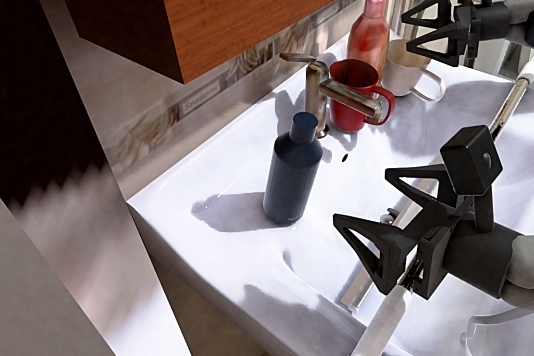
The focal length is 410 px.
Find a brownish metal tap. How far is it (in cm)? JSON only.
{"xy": [320, 91], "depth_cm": 60.4}
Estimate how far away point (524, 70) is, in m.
0.73
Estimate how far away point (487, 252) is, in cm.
31.9
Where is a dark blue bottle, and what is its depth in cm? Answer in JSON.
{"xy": [283, 190], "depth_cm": 49.2}
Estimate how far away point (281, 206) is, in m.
0.51
